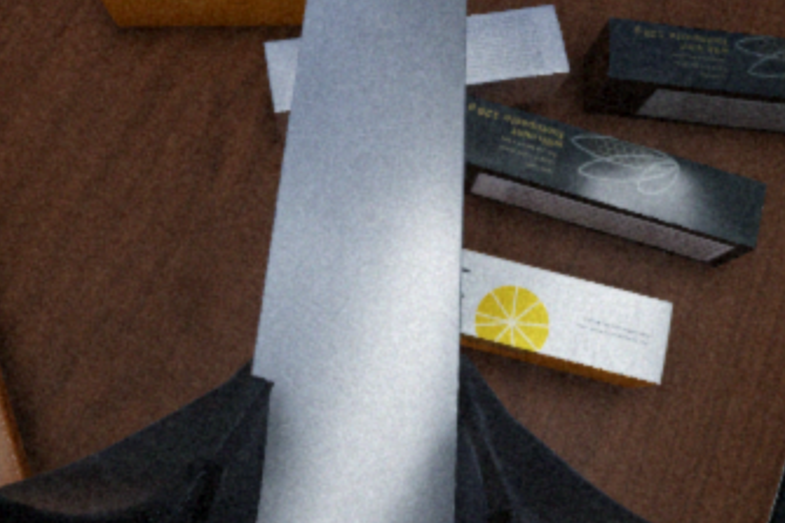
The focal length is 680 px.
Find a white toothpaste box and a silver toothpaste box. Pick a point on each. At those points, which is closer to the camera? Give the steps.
White toothpaste box: at (526, 329), depth ~ 34.4 cm
Silver toothpaste box: at (390, 162), depth ~ 13.3 cm
Depths: 13.3 < 34.4
Closer: silver toothpaste box
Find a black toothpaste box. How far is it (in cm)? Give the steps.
Location: (547, 165)
Edge pixels: (593, 231), (620, 141)
Apparent size = sqrt((620 - 593)**2 + (231 - 141)**2) = 94 px
Physical size ~ 5.4 cm
Distance from the camera = focal length * physical size / apparent size = 680 * 5.4 / 94 = 39.1 cm
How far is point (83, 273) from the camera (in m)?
0.376
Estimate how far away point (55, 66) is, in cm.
40.4
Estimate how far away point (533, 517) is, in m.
0.075
